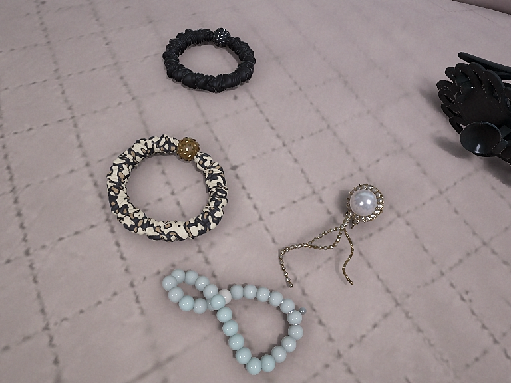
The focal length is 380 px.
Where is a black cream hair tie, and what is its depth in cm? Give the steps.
Position in the image: (149, 227)
Edges: (107, 193), (226, 183)
Size in pixels = sqrt((226 - 107)^2 + (193 - 183)^2) = 119 px
True size: about 5.5 cm
Depth = focal length * true size / size in pixels = 380 * 5.5 / 119 = 17.6 cm
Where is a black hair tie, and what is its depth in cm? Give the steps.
Position in the image: (183, 38)
Edges: (163, 62), (255, 59)
Size in pixels = sqrt((255 - 163)^2 + (62 - 59)^2) = 92 px
True size: about 5.7 cm
Depth = focal length * true size / size in pixels = 380 * 5.7 / 92 = 23.5 cm
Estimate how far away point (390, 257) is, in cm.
18.4
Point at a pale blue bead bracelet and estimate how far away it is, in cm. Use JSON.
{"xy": [179, 274], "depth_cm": 15.5}
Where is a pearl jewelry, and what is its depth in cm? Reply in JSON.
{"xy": [362, 197], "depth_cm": 17.9}
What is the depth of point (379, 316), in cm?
16.6
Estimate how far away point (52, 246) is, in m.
0.16
